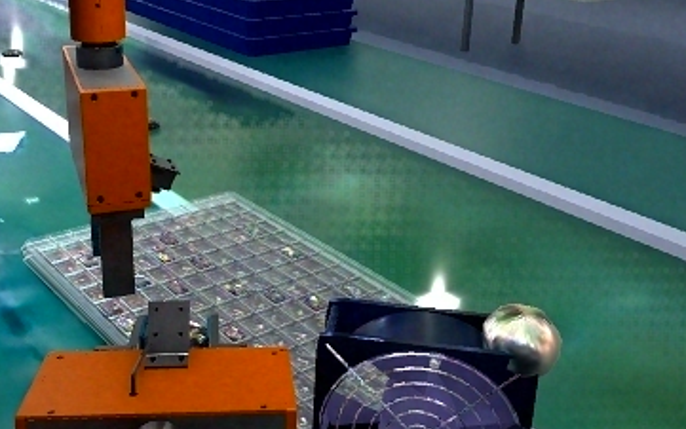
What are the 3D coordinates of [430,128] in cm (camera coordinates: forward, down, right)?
(155.3, -15.8, 15.7)

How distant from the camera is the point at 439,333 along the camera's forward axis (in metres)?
0.618

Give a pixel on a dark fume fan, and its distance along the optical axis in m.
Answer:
(422,414), 0.626 m

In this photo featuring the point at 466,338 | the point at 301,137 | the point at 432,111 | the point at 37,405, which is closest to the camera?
the point at 37,405

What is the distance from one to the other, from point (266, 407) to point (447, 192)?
849 millimetres

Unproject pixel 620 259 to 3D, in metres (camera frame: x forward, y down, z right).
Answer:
(1.137, 0.056, 0.359)

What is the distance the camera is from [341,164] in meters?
1.408

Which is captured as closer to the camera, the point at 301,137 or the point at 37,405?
the point at 37,405

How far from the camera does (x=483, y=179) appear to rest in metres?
1.378

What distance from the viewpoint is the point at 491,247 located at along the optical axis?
45.16 inches

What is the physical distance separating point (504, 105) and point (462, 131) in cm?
21.7

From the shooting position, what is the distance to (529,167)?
1.385 metres

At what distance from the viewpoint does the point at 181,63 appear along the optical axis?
6.478 ft

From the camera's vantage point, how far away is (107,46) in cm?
62.1

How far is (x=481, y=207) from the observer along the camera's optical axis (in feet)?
4.167

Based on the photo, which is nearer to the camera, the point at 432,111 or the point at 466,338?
the point at 466,338

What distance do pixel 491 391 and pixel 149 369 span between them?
9.09 inches

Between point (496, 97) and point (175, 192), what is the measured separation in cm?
78.4
